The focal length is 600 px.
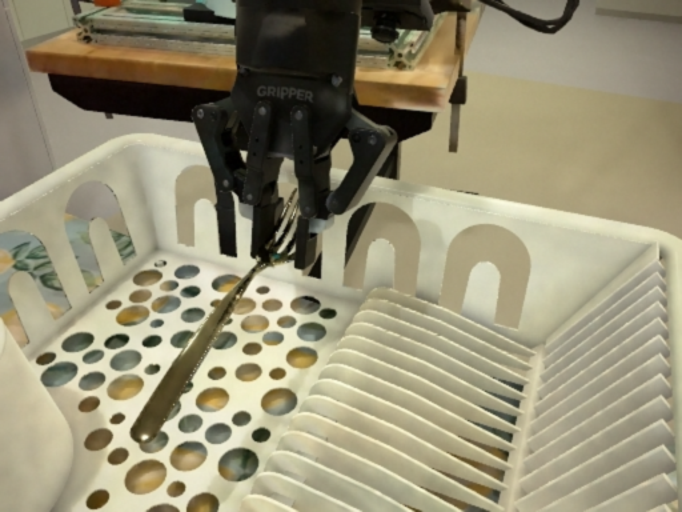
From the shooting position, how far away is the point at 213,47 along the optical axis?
2.748ft

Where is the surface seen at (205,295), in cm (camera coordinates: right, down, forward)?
(-11.2, 3.3, 50.0)

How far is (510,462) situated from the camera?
36.5 centimetres

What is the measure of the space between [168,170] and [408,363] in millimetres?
262

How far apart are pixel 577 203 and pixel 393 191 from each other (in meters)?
1.893

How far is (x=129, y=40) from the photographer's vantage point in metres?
0.869

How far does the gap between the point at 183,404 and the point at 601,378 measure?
26.2 centimetres

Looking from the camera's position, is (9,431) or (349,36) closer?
(9,431)

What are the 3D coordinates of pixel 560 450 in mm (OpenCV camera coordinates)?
(122, 108, 337)

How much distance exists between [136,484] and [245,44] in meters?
0.271

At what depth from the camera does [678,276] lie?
35.2 centimetres

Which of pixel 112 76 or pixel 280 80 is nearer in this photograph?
pixel 280 80

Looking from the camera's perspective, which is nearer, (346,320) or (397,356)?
(397,356)

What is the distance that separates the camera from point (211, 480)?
1.166 ft

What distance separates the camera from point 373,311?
44.1 cm

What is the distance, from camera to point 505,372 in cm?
42.1

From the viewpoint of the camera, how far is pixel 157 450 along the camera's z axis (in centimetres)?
38.7
